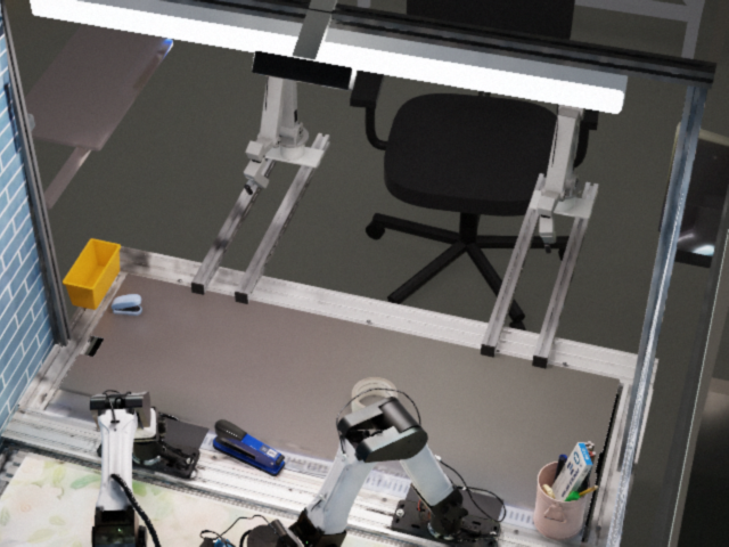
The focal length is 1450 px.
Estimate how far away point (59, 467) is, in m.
2.903
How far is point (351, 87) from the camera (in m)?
2.294
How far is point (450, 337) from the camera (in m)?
3.126
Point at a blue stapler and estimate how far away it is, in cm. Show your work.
Position in the image: (229, 439)
Edge pixels: (215, 432), (284, 466)
Size in the image = √((284 - 215)² + (466 - 432)²) = 77 px
True size ≈ 15.4 cm
Distance from the camera = focal length · true size / size in the image = 1450 · 15.4 / 77 = 290.0 cm
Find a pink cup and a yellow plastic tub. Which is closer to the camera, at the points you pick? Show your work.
Pink cup: pixel (571, 520), depth ≈ 268.9 cm
Yellow plastic tub: pixel (88, 285), depth ≈ 327.7 cm
Depths: 268.9 < 327.7
Closer to the camera: pink cup
